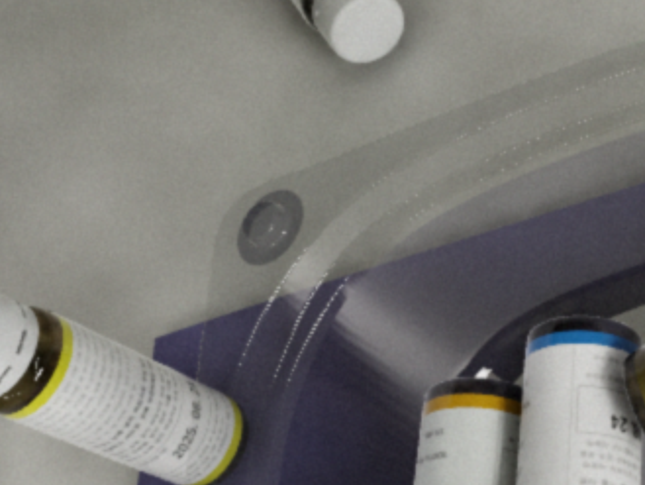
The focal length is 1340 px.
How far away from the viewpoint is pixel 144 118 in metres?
0.425

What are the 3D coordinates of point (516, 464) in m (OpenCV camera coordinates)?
(0.038, 0.043, 0.260)

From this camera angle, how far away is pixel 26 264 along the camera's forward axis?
42.9 centimetres

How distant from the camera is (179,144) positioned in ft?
1.340

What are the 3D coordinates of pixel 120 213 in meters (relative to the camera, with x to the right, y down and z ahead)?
(-0.057, -0.009, 0.411)

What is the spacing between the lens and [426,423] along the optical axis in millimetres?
269

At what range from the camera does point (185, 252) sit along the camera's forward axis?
1.263ft

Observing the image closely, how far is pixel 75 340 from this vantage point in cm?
29.8

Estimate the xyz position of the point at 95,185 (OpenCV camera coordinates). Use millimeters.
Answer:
(-67, -17, 425)

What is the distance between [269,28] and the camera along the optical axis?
406 millimetres

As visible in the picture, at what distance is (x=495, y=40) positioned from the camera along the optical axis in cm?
34.4

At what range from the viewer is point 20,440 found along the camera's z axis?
1.292 feet
